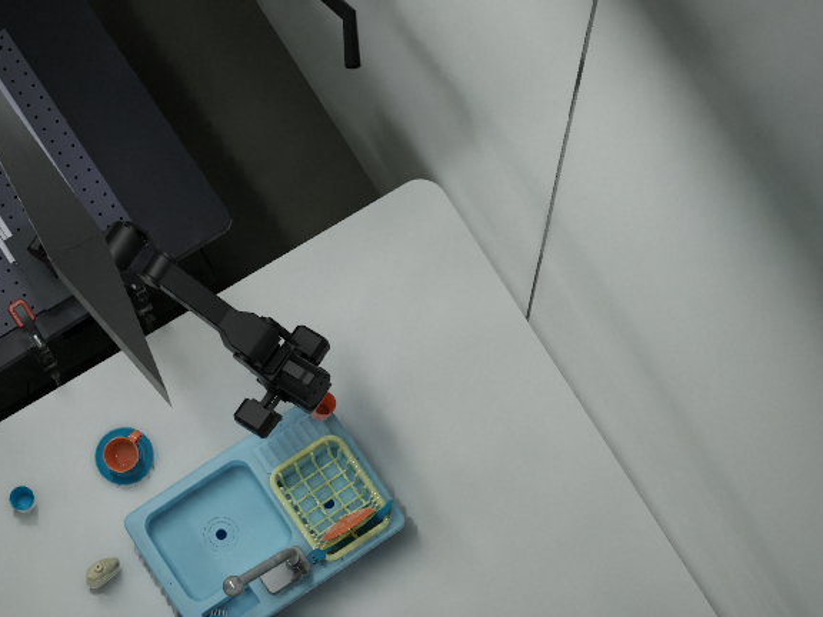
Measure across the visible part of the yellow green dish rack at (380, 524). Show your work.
Actual size ≈ 18.5 cm
Edge pixels: (299, 451), (361, 544)
Size in the image = √((361 − 299)² + (544 − 451)²) = 112 px
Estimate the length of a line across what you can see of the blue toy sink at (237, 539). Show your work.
Actual size ≈ 39.3 cm
Edge pixels: (163, 589), (363, 455)
Size in the image = √((363 − 163)² + (589 − 455)²) = 241 px
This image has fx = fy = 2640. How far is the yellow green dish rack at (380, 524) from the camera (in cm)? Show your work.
Depth = focal length × actual size / size in the image = 2640 × 18.5 / 112 = 436.1 cm
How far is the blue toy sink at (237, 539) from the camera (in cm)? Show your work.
Depth = focal length × actual size / size in the image = 2640 × 39.3 / 241 = 430.5 cm
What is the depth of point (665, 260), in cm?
343.3
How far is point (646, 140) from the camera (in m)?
3.193
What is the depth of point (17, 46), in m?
4.491
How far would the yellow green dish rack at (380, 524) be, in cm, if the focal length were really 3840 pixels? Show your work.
Depth = focal length × actual size / size in the image = 3840 × 18.5 / 112 = 634.3 cm
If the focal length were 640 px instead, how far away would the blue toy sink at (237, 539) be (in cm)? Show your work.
Depth = focal length × actual size / size in the image = 640 × 39.3 / 241 = 104.4 cm
